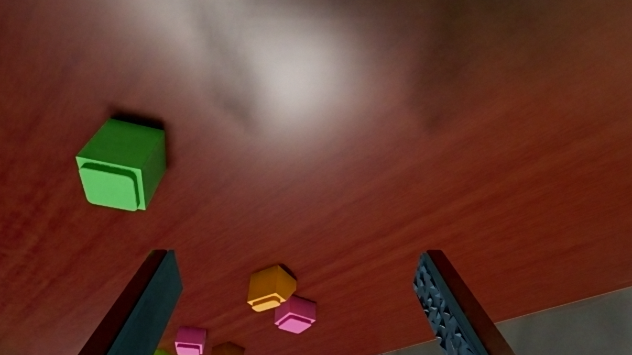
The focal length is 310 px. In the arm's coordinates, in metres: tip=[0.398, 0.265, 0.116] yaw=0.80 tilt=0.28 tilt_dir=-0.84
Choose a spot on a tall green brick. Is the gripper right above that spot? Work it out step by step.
Tall green brick: pixel (121, 150)
Going straight down, the gripper lands at: (299, 138)
Offset right in the image ≈ -0.096 m
Offset up in the image ≈ 0.008 m (measured parallel to the ground, though from here the point appears below the landing spot)
Image right, in the arm's axes = (cos(yaw), sin(yaw)) = (cos(0.80), sin(0.80)) = (0.697, 0.717)
Image up, in the arm's axes = (-sin(yaw), cos(yaw)) = (-0.717, 0.697)
Move = offset right · image right + offset up · image up = -0.096 · (0.697, 0.717) + 0.008 · (-0.717, 0.697) = (-0.073, -0.063) m
Goal = tip + move = (0.398, 0.265) + (-0.073, -0.063) = (0.325, 0.202) m
Distance to move = √((-0.073)² + (-0.063)²) = 0.096 m
Lined up (within 0.02 m)? 0.096 ≥ 0.02, so no
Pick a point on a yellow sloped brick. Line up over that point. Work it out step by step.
Yellow sloped brick: pixel (272, 283)
Going straight down, the gripper lands at: (299, 138)
Offset right in the image ≈ -0.024 m
Offset up in the image ≈ -0.138 m
Image right, in the arm's axes = (cos(yaw), sin(yaw)) = (cos(0.80), sin(0.80)) = (0.697, 0.717)
Image up, in the arm's axes = (-sin(yaw), cos(yaw)) = (-0.717, 0.697)
Move = offset right · image right + offset up · image up = -0.024 · (0.697, 0.717) + (-0.138) · (-0.717, 0.697) = (0.082, -0.113) m
Goal = tip + move = (0.398, 0.265) + (0.082, -0.113) = (0.480, 0.152) m
Distance to move = √(0.082² + (-0.113)²) = 0.140 m
Lined up already (within 0.02 m)? 0.140 ≥ 0.02, so no
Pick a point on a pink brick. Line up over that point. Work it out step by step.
Pink brick: pixel (297, 321)
Going straight down, the gripper lands at: (299, 138)
Offset right in the image ≈ -0.001 m
Offset up in the image ≈ -0.200 m
Image right, in the arm's axes = (cos(yaw), sin(yaw)) = (cos(0.80), sin(0.80)) = (0.697, 0.717)
Image up, in the arm's axes = (-sin(yaw), cos(yaw)) = (-0.717, 0.697)
Move = offset right · image right + offset up · image up = -0.001 · (0.697, 0.717) + (-0.200) · (-0.717, 0.697) = (0.143, -0.140) m
Goal = tip + move = (0.398, 0.265) + (0.143, -0.140) = (0.541, 0.125) m
Distance to move = √(0.143² + (-0.140)²) = 0.200 m
Lined up already (within 0.02 m)? 0.200 ≥ 0.02, so no
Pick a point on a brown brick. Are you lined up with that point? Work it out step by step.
Brown brick: pixel (229, 353)
Going straight down, the gripper lands at: (299, 138)
Offset right in the image ≈ -0.090 m
Offset up in the image ≈ -0.318 m
Image right, in the arm's axes = (cos(yaw), sin(yaw)) = (cos(0.80), sin(0.80)) = (0.697, 0.717)
Image up, in the arm's axes = (-sin(yaw), cos(yaw)) = (-0.717, 0.697)
Move = offset right · image right + offset up · image up = -0.090 · (0.697, 0.717) + (-0.318) · (-0.717, 0.697) = (0.165, -0.286) m
Goal = tip + move = (0.398, 0.265) + (0.165, -0.286) = (0.563, -0.021) m
Distance to move = √(0.165² + (-0.286)²) = 0.330 m
Lined up (within 0.02 m)? 0.330 ≥ 0.02, so no
